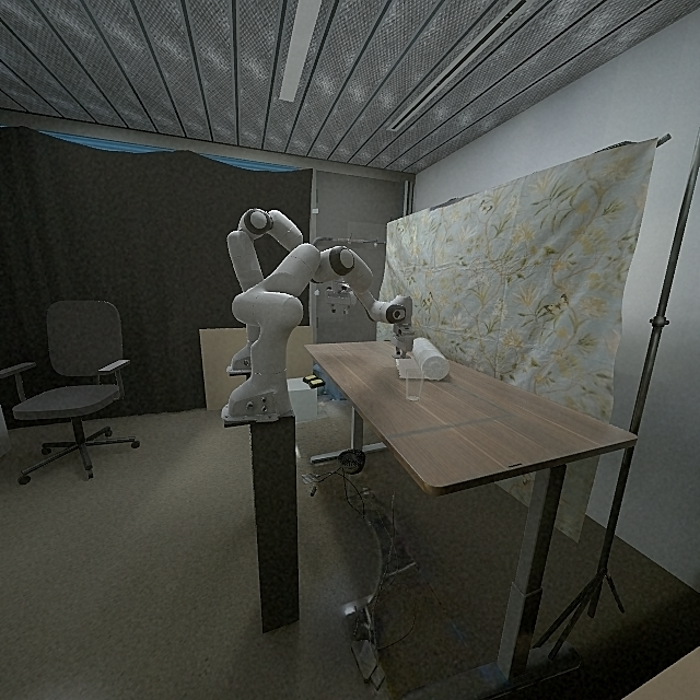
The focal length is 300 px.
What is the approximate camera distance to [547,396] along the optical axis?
3.845 ft

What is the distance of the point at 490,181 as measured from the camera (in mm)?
2268

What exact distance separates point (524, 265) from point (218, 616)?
187.5cm

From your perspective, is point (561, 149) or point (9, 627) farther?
point (561, 149)

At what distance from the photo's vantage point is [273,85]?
1777 millimetres

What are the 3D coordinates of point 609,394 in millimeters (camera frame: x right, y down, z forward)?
(874, 149, 1001)

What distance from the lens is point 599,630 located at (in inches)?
45.72

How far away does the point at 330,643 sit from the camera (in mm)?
1099

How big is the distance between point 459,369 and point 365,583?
42.55 inches

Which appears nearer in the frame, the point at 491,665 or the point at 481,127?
the point at 491,665

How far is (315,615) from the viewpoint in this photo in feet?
3.907

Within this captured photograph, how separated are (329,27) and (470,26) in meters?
0.636

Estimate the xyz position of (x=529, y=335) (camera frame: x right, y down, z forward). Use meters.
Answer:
(0.748, -0.061, 1.236)

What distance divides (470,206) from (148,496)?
2450mm

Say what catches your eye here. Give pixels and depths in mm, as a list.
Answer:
- clear plastic cup (411, 381): 1079 mm

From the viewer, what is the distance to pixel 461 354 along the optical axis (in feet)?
5.225

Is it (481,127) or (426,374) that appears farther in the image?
(481,127)

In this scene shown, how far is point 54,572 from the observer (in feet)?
4.381
